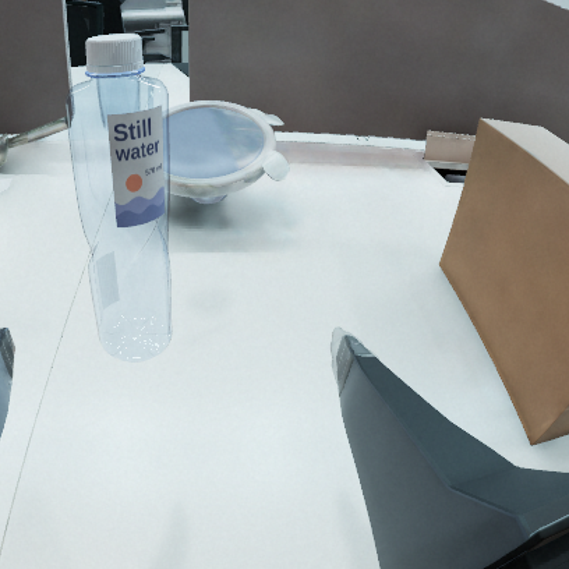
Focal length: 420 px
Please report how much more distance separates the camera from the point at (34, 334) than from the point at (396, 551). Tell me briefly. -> Roughly 8.8 inches farther from the camera.
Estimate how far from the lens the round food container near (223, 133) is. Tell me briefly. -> 18.1 inches from the camera.
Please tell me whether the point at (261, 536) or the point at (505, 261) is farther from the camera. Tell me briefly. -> The point at (505, 261) is farther.
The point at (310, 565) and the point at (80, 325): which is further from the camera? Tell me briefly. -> The point at (80, 325) is deeper.
